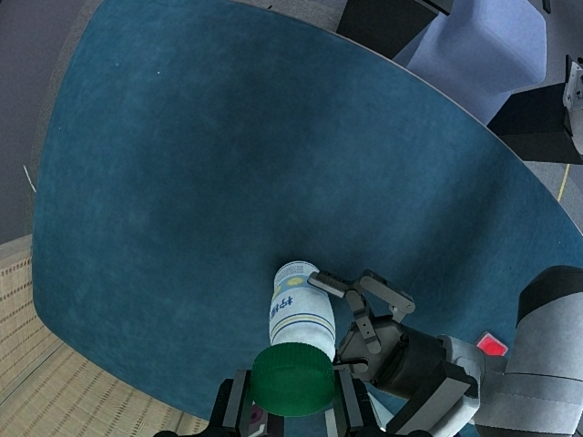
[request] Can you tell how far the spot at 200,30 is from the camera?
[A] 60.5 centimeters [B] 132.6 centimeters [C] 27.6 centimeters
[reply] C
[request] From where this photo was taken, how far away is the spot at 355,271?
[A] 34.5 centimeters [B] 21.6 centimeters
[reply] A
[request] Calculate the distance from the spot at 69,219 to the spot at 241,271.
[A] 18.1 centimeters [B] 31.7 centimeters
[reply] B
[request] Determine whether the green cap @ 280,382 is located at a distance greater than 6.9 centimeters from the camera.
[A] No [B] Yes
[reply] B
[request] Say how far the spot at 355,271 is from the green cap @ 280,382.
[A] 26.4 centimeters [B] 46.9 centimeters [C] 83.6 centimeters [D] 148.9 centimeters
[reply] A
